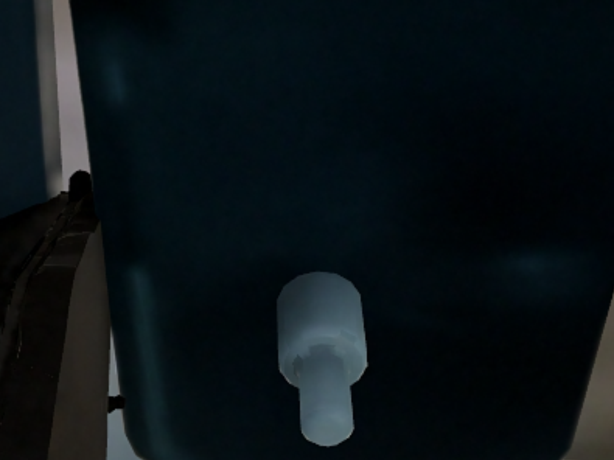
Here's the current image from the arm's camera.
**At what distance from the camera does the point at (394, 344) appear? Round it. Use a full sentence.**
The depth at the point at (394, 344) is 10 cm.

**Quick check: how far is the point at (392, 286) from the point at (104, 215)? Round it. Use a full sentence.**
The point at (392, 286) and the point at (104, 215) sit about 3 cm from each other.

**Let me know the depth of the point at (104, 215). Round it. Use a full sentence.**
The depth at the point at (104, 215) is 9 cm.

**Estimate the distance that separates the point at (547, 223) and the point at (296, 230). Round it. Use a full sentence.**
Taking depth into account, the point at (547, 223) and the point at (296, 230) are 2 cm apart.

**Is the point at (392, 286) more than 20 cm from where the picture was taken?**
No

**How far off is the point at (168, 314) from whoever took this picture? Round it. Use a full sentence.**
From where the picture was taken, the point at (168, 314) is about 10 cm away.

